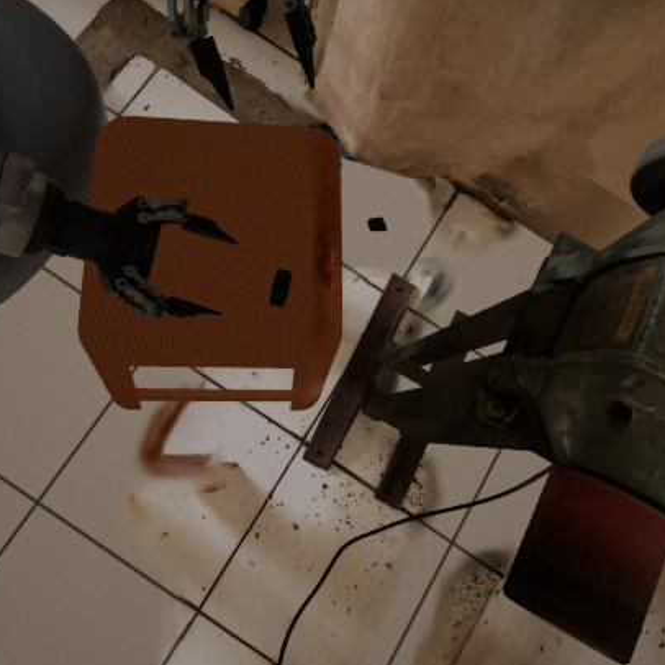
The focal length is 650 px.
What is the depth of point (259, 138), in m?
0.77
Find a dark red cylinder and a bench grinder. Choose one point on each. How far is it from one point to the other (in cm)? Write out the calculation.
Dark red cylinder: pixel (606, 592), depth ~ 37.6 cm
Bench grinder: pixel (629, 318), depth ~ 41.2 cm
Offset in the image plane ~ 15.9 cm
Depth offset = 41.2 - 37.6 = 3.6 cm
Straight-line distance = sqrt(offset in the image plane**2 + depth offset**2) = sqrt(15.9**2 + 3.6**2) = 16.3 cm
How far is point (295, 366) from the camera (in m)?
0.73
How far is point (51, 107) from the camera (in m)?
0.95
